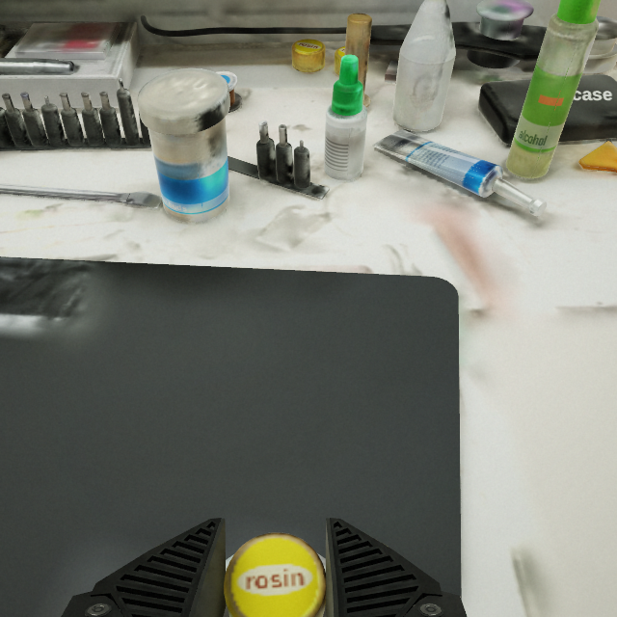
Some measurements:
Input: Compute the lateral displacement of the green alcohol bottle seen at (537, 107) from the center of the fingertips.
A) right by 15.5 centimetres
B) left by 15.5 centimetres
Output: A
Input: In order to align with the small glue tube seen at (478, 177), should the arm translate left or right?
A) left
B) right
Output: B
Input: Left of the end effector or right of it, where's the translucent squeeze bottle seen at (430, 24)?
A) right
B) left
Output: A
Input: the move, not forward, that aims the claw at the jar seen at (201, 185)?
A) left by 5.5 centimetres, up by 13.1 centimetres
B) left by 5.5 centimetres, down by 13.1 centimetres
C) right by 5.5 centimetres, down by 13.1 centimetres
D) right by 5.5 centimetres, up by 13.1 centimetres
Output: A
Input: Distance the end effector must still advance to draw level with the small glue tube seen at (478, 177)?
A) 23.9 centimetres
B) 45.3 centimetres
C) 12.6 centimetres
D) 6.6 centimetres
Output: A
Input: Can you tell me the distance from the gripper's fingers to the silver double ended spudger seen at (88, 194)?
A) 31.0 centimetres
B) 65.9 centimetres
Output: A
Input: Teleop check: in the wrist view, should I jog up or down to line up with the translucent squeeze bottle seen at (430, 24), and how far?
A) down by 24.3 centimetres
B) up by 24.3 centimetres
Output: B
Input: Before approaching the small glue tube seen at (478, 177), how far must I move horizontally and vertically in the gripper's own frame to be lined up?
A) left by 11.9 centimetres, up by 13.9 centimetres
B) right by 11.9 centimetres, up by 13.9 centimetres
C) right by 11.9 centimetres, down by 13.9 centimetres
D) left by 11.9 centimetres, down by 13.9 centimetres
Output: B
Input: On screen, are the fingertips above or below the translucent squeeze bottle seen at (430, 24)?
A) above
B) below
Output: B
